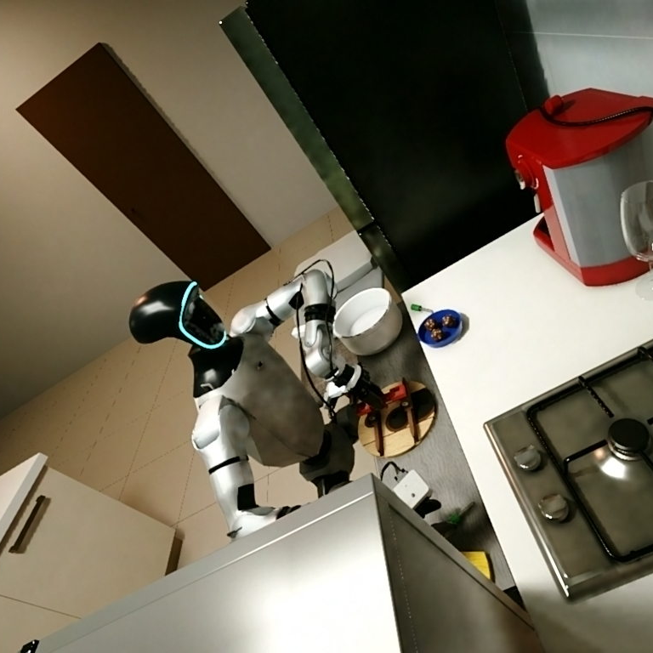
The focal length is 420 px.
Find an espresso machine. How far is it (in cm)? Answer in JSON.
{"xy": [560, 145], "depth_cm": 69.1}
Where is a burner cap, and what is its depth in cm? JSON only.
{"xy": [623, 438], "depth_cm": 57.6}
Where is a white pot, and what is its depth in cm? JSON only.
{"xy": [373, 309], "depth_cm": 128.6}
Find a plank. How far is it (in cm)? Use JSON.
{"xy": [394, 445], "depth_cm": 92.4}
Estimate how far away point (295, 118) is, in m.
0.971
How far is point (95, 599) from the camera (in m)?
1.605
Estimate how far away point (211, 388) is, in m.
0.794
